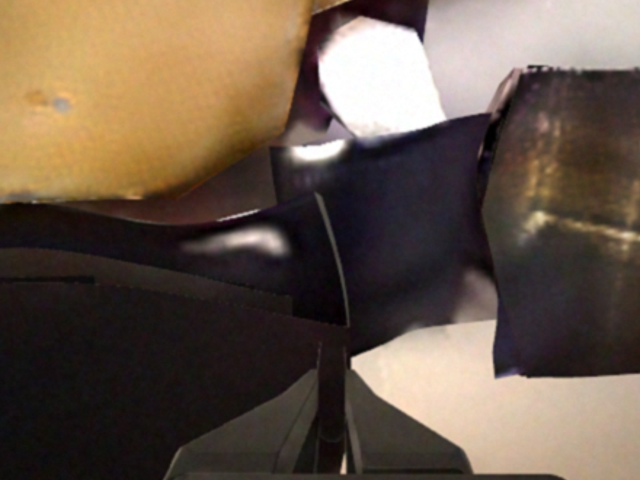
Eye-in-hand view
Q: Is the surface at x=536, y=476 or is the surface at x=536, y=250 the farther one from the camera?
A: The surface at x=536, y=250 is more distant.
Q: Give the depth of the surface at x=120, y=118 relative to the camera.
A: Estimated at 15.9cm.
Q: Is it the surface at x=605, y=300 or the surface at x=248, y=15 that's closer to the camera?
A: The surface at x=248, y=15 sits closer.
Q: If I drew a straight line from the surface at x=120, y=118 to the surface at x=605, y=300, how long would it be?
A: ~18.1cm
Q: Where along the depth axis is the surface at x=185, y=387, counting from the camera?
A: The camera is 16.7cm from the surface at x=185, y=387.
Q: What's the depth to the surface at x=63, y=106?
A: Looks like 15.4cm.
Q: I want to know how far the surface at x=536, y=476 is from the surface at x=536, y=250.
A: Looks like 11.3cm.
